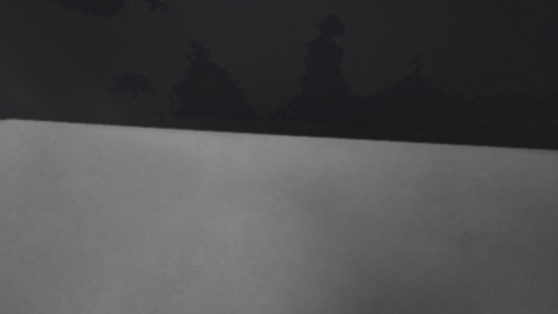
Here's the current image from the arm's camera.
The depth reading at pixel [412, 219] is 247 millimetres.
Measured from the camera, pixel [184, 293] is 221 millimetres away.
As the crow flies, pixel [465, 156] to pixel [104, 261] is 235 millimetres.
